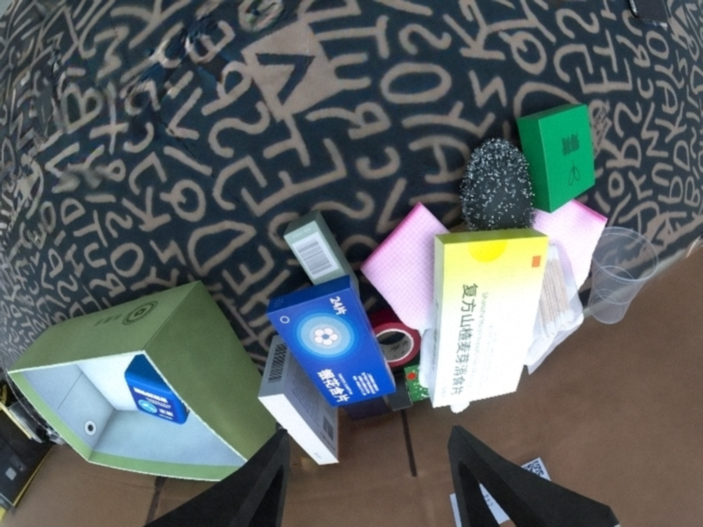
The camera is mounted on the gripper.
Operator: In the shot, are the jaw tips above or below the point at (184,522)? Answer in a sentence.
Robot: In the shot, the jaw tips are above the point at (184,522).
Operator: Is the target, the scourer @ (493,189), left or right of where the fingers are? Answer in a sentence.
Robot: In this image, the scourer @ (493,189) sits on the gripper's right.
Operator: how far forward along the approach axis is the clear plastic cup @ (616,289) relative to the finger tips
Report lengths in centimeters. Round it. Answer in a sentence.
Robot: Projected onto the approach axis, the distance from the fingertips to the clear plastic cup @ (616,289) comes to 7 cm.
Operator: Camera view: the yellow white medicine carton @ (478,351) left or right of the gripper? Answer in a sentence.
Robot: The yellow white medicine carton @ (478,351) is positioned to the gripper's right.
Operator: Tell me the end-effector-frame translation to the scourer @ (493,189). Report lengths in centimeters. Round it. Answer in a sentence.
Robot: In the end effector's own frame, reaching the scourer @ (493,189) takes a move of 7 cm to the right, 10 cm up and 8 cm forward.
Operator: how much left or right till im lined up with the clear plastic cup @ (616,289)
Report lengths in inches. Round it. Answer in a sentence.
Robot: Measured left/right from the fingertips, the clear plastic cup @ (616,289) sits 8 in to the right.
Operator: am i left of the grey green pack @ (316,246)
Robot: No.
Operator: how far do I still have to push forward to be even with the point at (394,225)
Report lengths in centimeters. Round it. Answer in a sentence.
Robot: Along where the gripper points, the separation between its tips and the point at (394,225) is 11 cm.
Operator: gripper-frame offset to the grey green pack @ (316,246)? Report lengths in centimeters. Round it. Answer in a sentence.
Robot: Using the gripper's own axes, the move from the fingertips to the grey green pack @ (316,246) is 3 cm to the left, 6 cm up and 9 cm forward.
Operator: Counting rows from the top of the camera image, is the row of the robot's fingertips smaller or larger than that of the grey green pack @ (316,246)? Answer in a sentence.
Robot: The row number is larger for the robot's fingertips.
